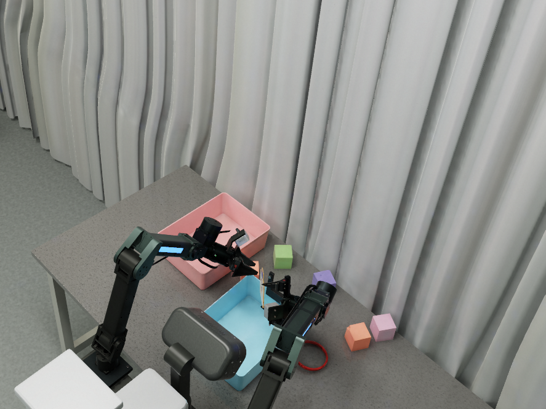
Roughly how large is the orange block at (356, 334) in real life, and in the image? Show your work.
Actual size ≈ 8.6 cm
Edge pixels: (352, 324), (363, 348)
Size in the image = √((363 - 352)² + (348 - 324)²) = 26 px
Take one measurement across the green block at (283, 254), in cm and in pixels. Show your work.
Actual size ≈ 8.4 cm
Edge pixels: (283, 244), (283, 268)
Size in the image = 268 - 244 = 24 px
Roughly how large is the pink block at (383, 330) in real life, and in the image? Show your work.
Actual size ≈ 8.5 cm
Edge pixels: (381, 314), (385, 340)
Size in the image = √((385 - 381)² + (340 - 314)²) = 26 px
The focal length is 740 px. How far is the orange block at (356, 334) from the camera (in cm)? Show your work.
Distance from the camera = focal length × actual size / size in the image = 740 × 8.6 / 26 = 244.8 cm
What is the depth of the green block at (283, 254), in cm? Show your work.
Distance from the camera = focal length × actual size / size in the image = 740 × 8.4 / 24 = 259.0 cm
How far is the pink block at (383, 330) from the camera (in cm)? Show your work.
Distance from the camera = focal length × actual size / size in the image = 740 × 8.5 / 26 = 241.9 cm
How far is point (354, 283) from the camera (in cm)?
252.0
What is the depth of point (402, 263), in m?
2.292
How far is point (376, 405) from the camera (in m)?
2.259
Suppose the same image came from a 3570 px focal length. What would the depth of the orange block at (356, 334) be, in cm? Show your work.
Distance from the camera = focal length × actual size / size in the image = 3570 × 8.6 / 26 = 1180.8 cm
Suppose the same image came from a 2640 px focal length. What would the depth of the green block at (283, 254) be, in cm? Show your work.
Distance from the camera = focal length × actual size / size in the image = 2640 × 8.4 / 24 = 924.0 cm
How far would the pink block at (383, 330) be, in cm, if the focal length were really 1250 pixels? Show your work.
Distance from the camera = focal length × actual size / size in the image = 1250 × 8.5 / 26 = 408.7 cm
